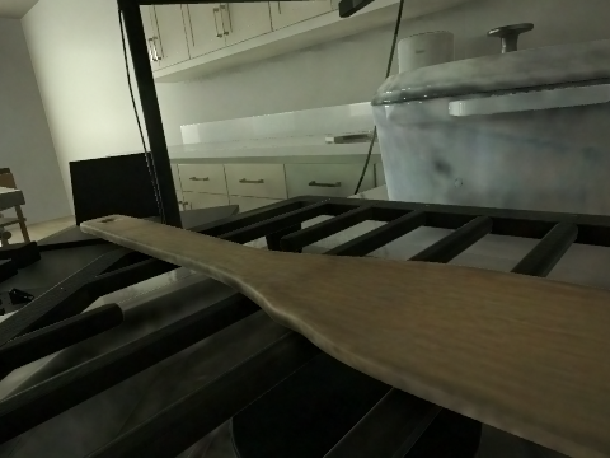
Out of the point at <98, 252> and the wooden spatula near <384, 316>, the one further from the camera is the point at <98, 252>.
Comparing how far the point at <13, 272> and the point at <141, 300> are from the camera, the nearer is the point at <141, 300>.
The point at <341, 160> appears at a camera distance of 60.2 inches.
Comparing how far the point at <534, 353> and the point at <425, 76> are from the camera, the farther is the point at <425, 76>.
